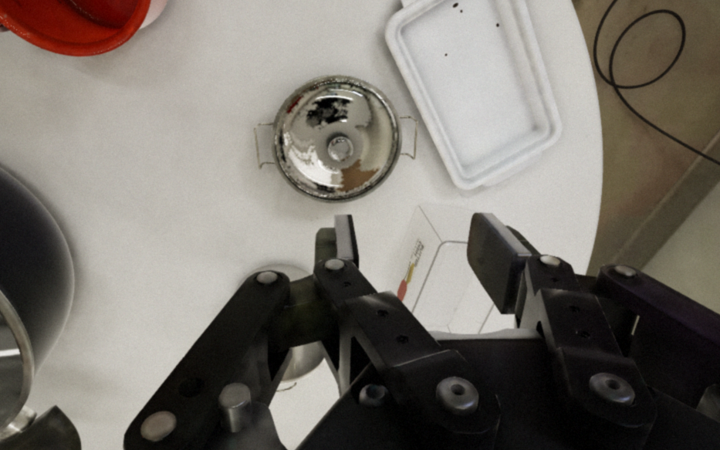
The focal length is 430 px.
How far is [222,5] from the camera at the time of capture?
1.009 feet

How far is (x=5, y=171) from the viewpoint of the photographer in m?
0.33

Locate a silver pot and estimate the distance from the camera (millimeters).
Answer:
[303,193], 346 millimeters

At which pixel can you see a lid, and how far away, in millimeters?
(312, 150), 323 millimeters

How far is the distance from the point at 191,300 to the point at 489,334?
38.1cm

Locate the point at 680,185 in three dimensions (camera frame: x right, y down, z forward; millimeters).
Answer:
(977, -120, 1358)

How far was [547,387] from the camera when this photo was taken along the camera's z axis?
0.277 feet

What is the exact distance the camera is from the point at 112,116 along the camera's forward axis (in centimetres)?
33.0

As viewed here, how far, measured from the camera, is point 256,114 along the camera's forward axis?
0.35 meters

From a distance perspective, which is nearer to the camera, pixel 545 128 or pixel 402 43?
pixel 402 43

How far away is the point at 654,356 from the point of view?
0.359 feet

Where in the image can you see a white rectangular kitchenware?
(506, 97)

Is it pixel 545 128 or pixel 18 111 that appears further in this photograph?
pixel 545 128

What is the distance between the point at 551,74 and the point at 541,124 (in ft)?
0.13

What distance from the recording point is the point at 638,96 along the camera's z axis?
1.21 m

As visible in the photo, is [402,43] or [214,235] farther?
[214,235]

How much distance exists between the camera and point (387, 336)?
3.42 inches

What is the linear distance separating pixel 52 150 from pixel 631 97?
1337 mm

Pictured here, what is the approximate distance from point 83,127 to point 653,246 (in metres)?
1.54

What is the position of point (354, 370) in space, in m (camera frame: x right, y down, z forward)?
(-0.001, 0.034, 0.101)
